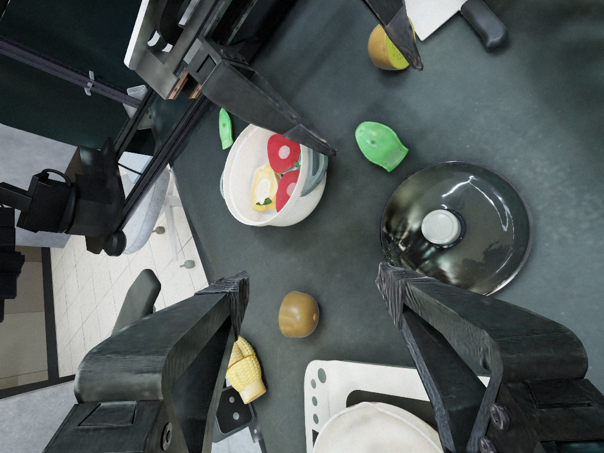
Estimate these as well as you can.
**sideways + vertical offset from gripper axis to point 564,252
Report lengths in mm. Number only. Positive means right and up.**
175, -25

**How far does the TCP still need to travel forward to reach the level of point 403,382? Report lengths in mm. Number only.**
31

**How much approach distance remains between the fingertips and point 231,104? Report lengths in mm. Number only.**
57

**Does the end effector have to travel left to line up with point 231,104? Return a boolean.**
True

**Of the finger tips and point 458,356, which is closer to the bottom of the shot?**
Point 458,356

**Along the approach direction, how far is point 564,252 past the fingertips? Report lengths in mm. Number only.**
55

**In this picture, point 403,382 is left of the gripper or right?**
right

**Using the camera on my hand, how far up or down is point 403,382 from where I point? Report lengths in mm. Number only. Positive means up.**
-123

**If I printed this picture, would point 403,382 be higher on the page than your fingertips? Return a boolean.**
False

